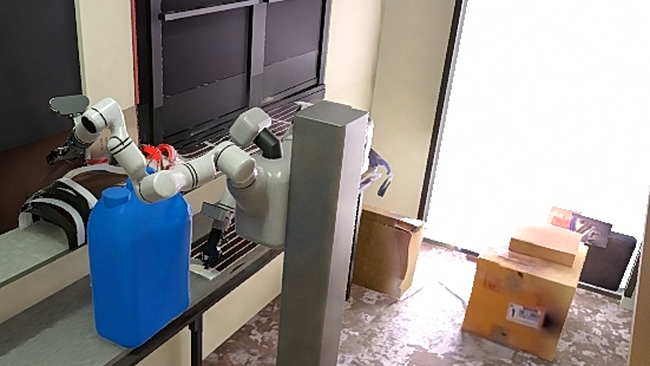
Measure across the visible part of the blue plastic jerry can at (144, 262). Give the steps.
Actual span ≈ 30.5 cm
Endpoints: (89, 262), (189, 262)
Span in the image = 189 - 89 = 100 px
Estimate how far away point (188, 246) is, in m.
1.891
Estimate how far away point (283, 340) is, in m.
2.050
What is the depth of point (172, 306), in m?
1.924
